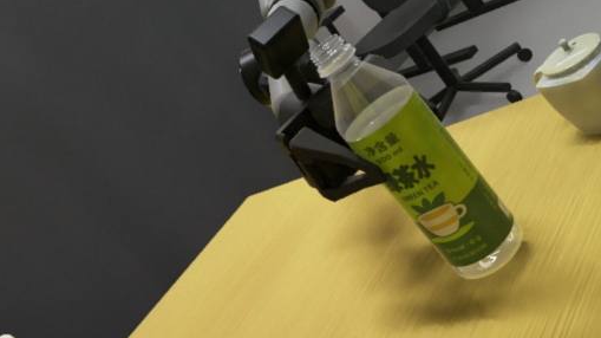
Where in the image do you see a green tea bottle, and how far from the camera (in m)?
(371,123), 0.523 m

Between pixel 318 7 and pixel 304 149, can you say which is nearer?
pixel 304 149

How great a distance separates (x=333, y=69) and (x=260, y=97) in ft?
0.793

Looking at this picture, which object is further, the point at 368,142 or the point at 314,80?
the point at 314,80

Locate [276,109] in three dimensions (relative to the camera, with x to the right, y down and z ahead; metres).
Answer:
(-0.021, -0.053, 0.660)

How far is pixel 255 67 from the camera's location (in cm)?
74.7

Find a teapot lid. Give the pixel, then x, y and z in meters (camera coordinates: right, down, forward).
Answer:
[562,62], at (0.224, -0.091, 0.633)

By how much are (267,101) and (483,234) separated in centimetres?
29.5

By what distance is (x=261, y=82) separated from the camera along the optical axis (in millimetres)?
708

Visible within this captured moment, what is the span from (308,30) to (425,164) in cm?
34.7

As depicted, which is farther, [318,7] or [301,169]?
[318,7]

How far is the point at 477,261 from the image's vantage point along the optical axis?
1.846 ft

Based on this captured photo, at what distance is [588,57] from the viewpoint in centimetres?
61.7

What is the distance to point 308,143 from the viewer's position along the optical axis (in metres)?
0.571

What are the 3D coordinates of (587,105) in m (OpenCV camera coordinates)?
(0.244, -0.054, 0.629)

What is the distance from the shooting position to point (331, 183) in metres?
0.598

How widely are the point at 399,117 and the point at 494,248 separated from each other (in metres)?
0.127

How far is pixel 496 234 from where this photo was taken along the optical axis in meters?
0.557

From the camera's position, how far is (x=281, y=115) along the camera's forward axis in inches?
25.65
